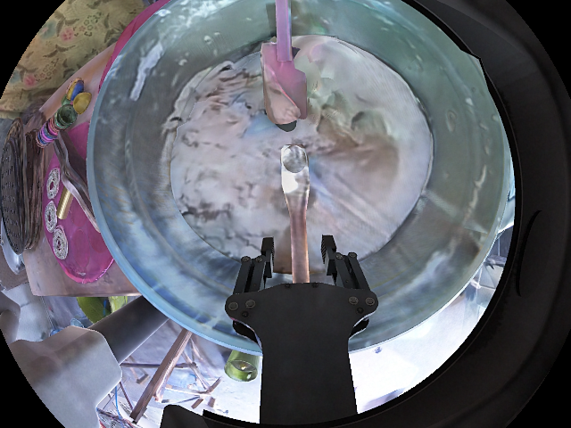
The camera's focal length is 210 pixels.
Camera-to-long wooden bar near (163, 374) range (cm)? 77.7
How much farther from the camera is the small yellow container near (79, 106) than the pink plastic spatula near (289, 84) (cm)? 5.6
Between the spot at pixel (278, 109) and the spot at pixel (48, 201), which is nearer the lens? spot at pixel (278, 109)
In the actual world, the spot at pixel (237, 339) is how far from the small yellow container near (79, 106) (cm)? 60.3
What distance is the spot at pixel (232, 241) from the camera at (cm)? 23.0
